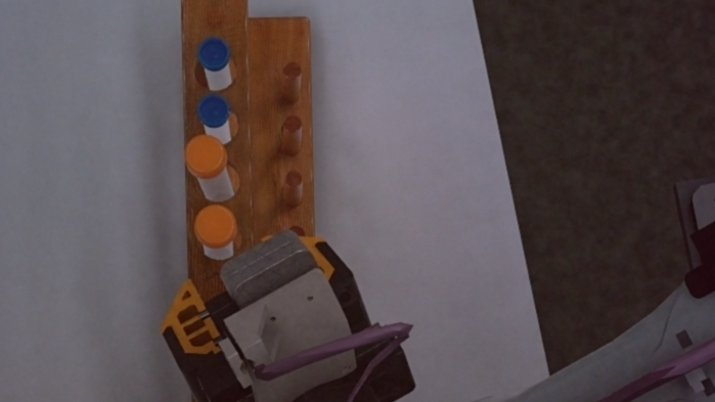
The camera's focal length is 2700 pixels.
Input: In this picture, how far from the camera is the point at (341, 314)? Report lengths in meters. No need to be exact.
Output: 1.3 m
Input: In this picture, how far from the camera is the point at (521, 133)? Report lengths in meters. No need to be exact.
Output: 2.1 m
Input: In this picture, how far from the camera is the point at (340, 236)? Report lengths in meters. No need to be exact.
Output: 1.5 m
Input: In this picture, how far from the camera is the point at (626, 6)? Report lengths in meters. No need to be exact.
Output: 2.1 m
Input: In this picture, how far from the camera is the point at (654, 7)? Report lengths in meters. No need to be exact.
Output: 2.1 m
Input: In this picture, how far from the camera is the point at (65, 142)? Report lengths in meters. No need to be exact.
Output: 1.5 m
